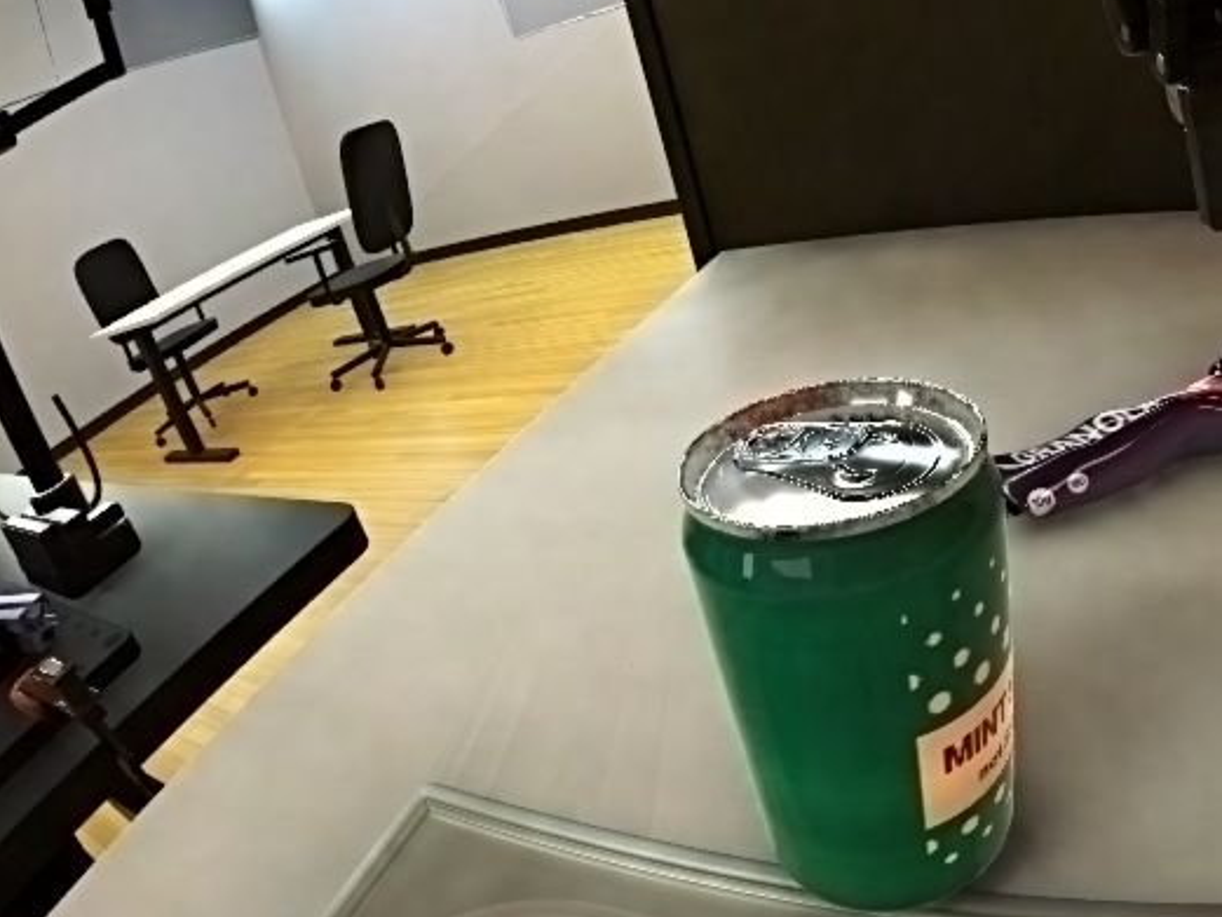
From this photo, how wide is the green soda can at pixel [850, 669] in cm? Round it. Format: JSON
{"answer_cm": 5}
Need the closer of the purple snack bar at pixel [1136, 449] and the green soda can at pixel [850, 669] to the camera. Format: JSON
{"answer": "green soda can"}
